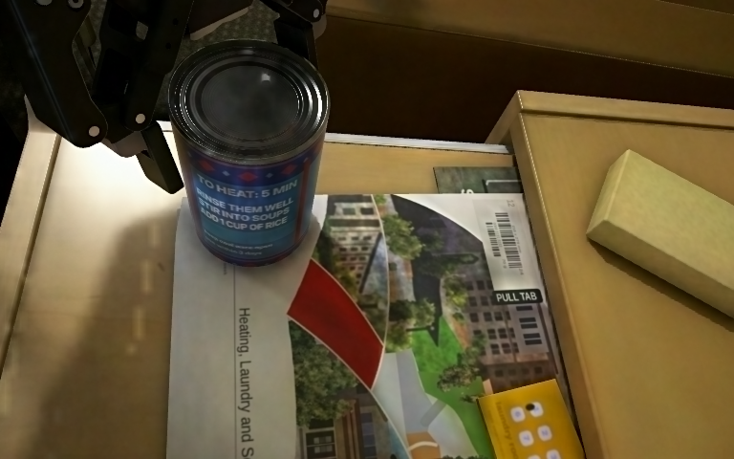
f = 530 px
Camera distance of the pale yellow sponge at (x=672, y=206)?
roughly 33.8 centimeters

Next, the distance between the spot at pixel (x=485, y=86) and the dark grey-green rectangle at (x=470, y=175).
roughly 17.4 centimeters

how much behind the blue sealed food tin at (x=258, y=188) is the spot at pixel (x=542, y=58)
roughly 24.8 centimeters

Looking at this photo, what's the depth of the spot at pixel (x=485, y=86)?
roughly 52.5 centimeters

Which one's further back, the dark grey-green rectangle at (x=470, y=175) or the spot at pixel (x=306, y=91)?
the dark grey-green rectangle at (x=470, y=175)

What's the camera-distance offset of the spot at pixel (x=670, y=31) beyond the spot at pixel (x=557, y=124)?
roughly 14.2 centimeters

